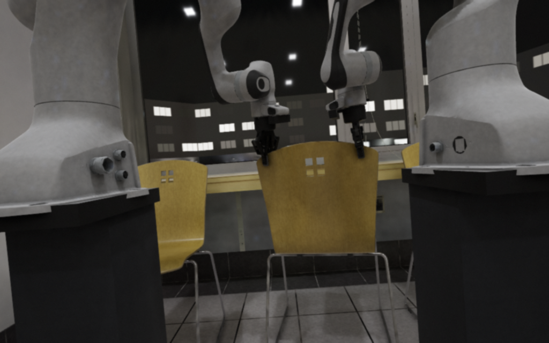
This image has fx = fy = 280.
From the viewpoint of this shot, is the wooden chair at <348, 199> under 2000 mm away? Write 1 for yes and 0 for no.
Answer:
1
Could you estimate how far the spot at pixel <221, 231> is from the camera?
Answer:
approximately 1996 mm
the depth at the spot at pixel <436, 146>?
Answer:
approximately 403 mm
